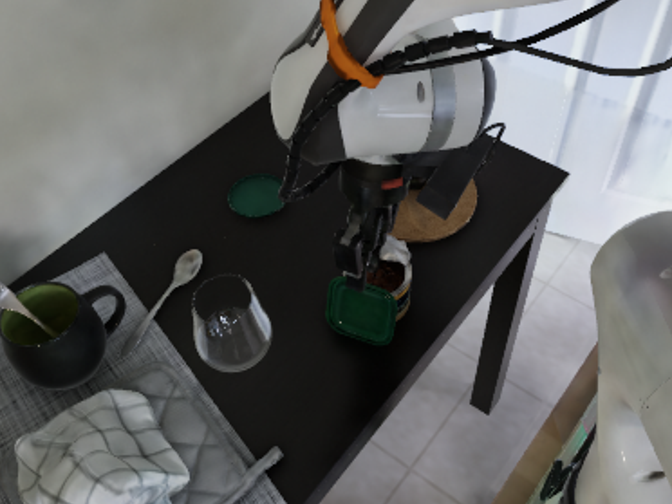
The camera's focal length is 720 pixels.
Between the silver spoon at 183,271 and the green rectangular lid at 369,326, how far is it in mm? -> approx. 270 mm
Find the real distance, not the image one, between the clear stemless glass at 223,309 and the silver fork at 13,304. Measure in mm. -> approx. 229 mm
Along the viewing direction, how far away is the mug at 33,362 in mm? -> approx. 804 mm
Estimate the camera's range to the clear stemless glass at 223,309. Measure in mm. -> approx. 900 mm
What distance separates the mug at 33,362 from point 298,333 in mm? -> approx. 299 mm
